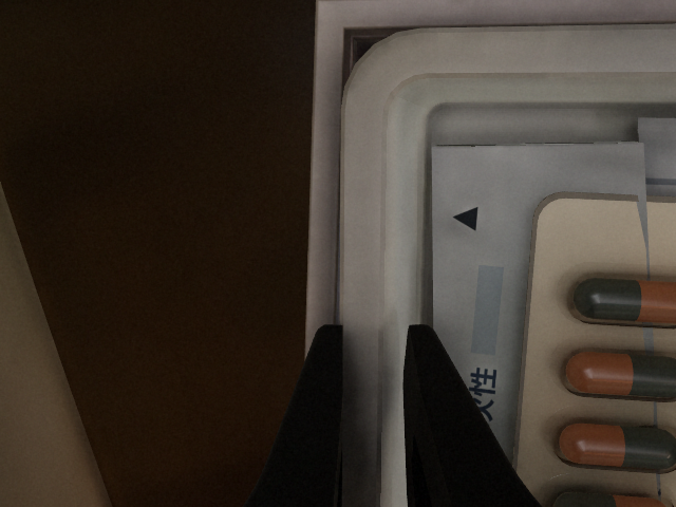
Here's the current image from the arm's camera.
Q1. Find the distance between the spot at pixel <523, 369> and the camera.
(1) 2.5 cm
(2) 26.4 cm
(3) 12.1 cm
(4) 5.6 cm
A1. (3)

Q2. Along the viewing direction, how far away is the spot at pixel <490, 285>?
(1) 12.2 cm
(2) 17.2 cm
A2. (1)

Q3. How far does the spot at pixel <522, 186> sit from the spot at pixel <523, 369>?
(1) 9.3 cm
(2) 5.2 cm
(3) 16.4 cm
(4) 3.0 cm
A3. (4)

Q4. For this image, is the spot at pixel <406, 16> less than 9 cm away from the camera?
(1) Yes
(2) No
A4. (2)

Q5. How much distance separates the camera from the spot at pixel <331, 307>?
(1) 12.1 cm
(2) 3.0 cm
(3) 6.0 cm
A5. (1)

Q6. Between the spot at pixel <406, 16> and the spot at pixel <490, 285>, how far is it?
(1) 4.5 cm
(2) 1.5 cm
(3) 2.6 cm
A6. (1)

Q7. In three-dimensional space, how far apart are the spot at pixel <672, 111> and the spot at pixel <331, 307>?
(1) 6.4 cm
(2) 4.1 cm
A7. (1)

